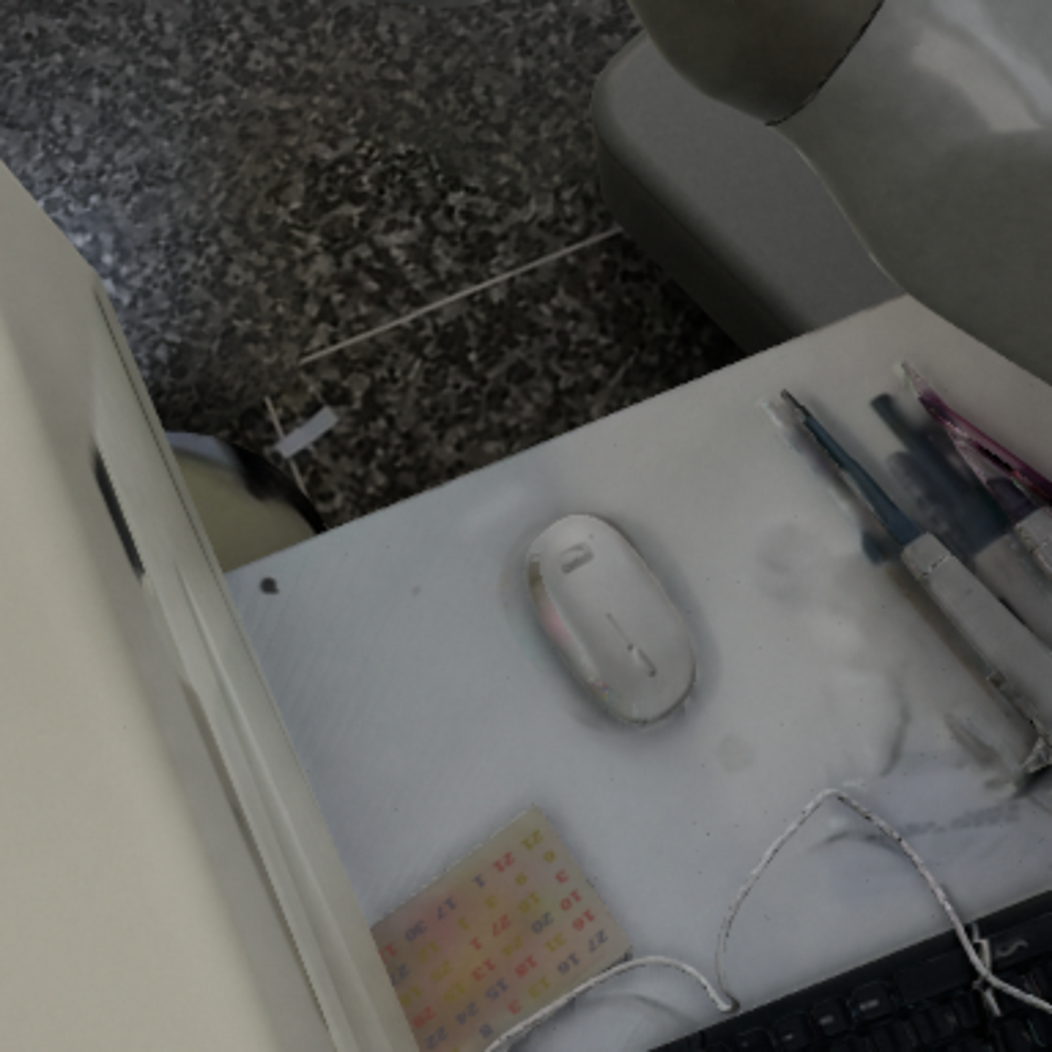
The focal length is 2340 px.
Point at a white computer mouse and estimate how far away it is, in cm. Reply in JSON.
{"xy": [653, 658], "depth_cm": 109.5}
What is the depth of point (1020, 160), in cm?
55.5
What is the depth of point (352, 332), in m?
2.110
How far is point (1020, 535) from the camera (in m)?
1.097
